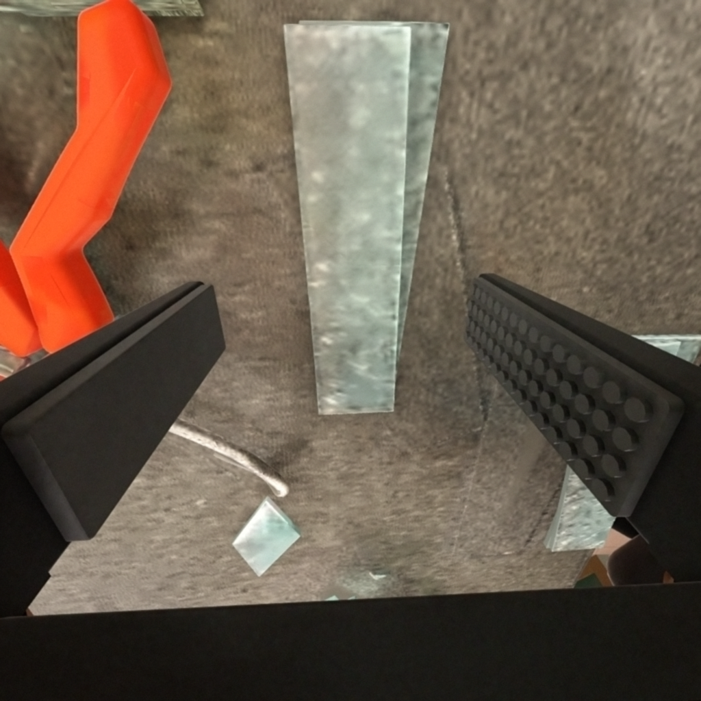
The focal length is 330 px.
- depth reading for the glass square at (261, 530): 22 centimetres
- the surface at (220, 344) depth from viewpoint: 10 centimetres
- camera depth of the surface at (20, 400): 4 centimetres
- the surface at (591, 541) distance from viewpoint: 22 centimetres
